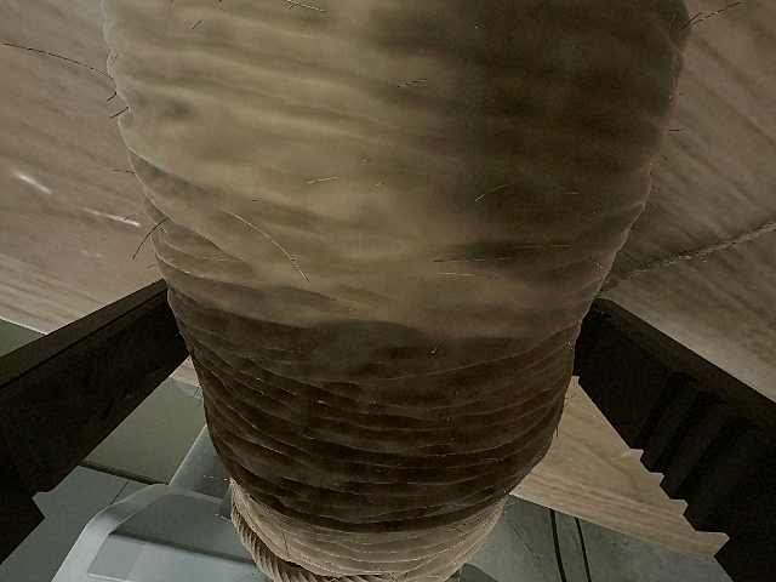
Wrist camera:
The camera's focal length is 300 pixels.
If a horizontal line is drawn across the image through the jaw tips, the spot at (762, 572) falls below it.
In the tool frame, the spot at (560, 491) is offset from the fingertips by 8.7 cm right, 12.4 cm down and 4.0 cm forward.
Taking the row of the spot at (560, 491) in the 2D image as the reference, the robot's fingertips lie above it.
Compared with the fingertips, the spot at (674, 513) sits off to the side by 15.3 cm right.
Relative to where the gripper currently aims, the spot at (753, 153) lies 9.4 cm right and 3.4 cm up.
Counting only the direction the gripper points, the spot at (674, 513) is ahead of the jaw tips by 4.2 cm.
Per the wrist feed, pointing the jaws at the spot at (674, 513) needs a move down.
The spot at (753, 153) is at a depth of 7.9 cm.
